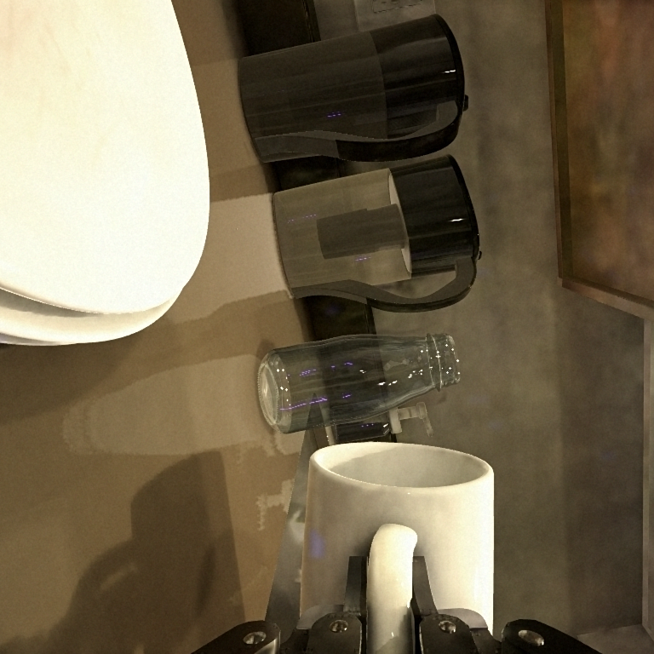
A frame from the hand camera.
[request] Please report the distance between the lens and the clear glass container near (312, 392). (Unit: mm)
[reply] 322
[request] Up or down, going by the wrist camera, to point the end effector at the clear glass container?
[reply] up
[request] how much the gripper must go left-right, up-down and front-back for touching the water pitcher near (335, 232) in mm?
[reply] left: 53, up: 256 and forward: 349
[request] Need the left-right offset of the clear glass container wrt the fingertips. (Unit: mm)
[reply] left: 52
